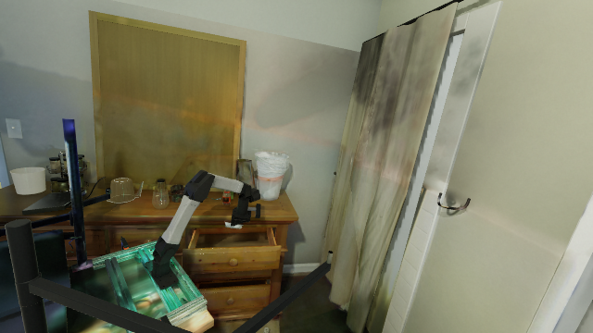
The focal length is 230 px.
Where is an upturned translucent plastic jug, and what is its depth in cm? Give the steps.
Pixel: (121, 188)
Endpoints: (122, 202), (128, 178)
Apparent span = sqrt((128 - 122)^2 + (202 - 178)^2) = 25 px
Actual span ≈ 14.6 cm
Depth = focal length * actual span / apparent span = 230 * 14.6 / 25 = 134.3 cm
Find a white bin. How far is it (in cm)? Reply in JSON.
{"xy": [271, 163], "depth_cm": 155.1}
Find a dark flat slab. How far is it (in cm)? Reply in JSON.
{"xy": [52, 199], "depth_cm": 122.7}
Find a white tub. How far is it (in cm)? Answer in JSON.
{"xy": [27, 185], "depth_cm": 132.2}
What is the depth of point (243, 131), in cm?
176.7
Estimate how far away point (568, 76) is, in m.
0.732
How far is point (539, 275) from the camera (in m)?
0.772
